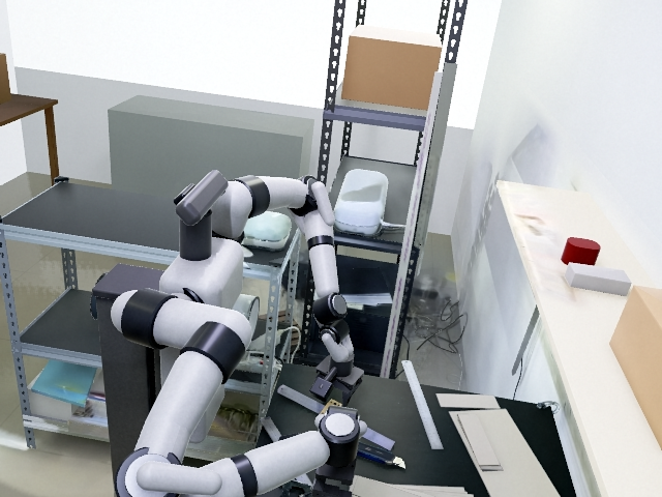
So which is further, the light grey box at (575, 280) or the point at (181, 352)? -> light grey box at (575, 280)
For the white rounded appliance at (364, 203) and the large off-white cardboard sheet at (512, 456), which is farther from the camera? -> white rounded appliance
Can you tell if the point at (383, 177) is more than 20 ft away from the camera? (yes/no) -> no
